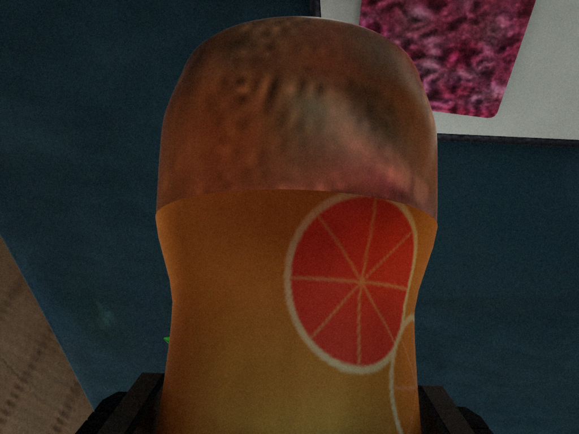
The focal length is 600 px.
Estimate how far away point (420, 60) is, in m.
0.217
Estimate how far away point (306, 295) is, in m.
0.115
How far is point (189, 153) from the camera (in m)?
0.125
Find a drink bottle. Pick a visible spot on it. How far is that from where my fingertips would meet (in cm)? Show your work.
Where the fingertips would meet: pixel (290, 420), depth ~ 14.6 cm
Drink bottle: pixel (286, 280), depth ~ 11.5 cm
Forward = object depth - fingertip depth = 11.5 - 14.6 = -3.1 cm
Right of the fingertips ~ -0.1 cm
Down from the fingertips ~ -3.7 cm
Straight-line distance = sqrt(forward**2 + right**2 + down**2) = sqrt((-3.1)**2 + (-0.1)**2 + (-3.7)**2) = 4.8 cm
